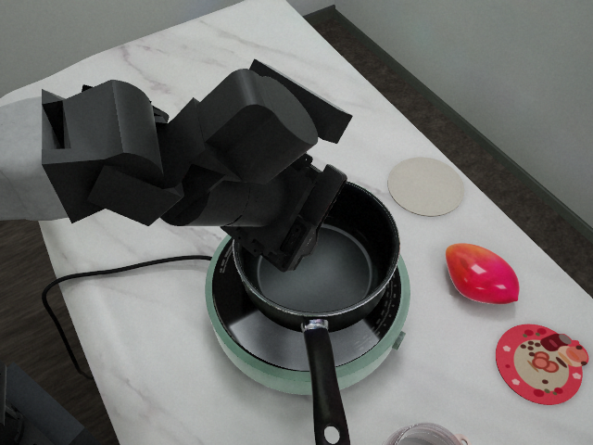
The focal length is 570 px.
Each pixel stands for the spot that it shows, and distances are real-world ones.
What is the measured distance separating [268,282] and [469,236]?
0.334 metres

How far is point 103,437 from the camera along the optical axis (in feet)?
4.571

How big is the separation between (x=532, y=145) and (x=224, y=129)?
5.374 ft

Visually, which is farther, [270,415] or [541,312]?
[541,312]

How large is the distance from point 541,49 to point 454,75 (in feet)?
1.244

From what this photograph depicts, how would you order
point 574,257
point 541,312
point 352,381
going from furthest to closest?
1. point 574,257
2. point 541,312
3. point 352,381

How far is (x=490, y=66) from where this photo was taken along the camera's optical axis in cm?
178.5

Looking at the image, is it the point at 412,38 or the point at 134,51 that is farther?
the point at 412,38

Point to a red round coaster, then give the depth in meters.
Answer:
(543, 361), 0.750 meters

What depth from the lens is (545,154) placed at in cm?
175.7

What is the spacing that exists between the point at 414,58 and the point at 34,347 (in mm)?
1569

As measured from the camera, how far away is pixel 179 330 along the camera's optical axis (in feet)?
2.542

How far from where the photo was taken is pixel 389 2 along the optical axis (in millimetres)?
2062

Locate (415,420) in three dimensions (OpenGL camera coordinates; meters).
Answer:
(0.148, -0.245, -0.707)

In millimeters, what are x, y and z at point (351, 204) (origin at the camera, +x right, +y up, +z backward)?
(74, 24, -763)

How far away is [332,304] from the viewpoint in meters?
0.717

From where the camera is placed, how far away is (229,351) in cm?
70.5

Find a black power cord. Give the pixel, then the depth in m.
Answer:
(97,273), 0.816 m

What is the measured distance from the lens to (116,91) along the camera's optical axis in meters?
0.362
